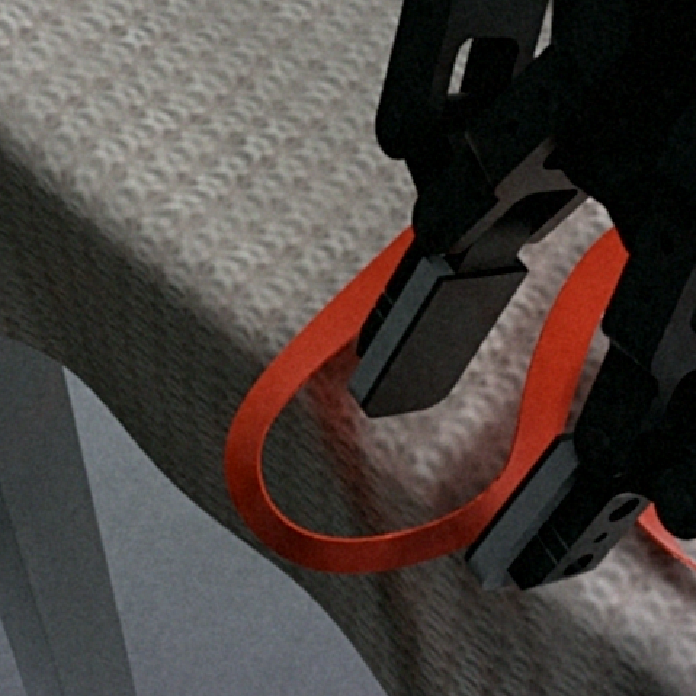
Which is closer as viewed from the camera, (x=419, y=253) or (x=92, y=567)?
(x=419, y=253)

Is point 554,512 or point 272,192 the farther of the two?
point 272,192

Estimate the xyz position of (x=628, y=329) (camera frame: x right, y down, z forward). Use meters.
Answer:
(0.044, -0.003, 0.320)

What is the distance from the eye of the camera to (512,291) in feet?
1.234

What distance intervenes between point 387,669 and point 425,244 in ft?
0.501

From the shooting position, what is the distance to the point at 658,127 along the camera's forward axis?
0.318m

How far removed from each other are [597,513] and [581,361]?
0.081 meters

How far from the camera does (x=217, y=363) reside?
0.454 meters

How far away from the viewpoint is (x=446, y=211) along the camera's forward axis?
355 millimetres

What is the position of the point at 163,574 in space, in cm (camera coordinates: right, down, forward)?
(-11.2, 13.8, 122.5)

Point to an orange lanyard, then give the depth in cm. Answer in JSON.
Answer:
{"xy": [263, 401], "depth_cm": 40.7}

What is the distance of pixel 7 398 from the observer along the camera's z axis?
2.397 feet

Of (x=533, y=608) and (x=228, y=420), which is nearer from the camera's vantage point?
(x=533, y=608)

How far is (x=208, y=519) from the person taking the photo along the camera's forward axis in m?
1.245

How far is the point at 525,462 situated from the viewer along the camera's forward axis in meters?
0.400

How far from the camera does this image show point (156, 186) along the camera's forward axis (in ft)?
1.468

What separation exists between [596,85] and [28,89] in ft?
0.601

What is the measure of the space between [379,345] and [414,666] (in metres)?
0.116
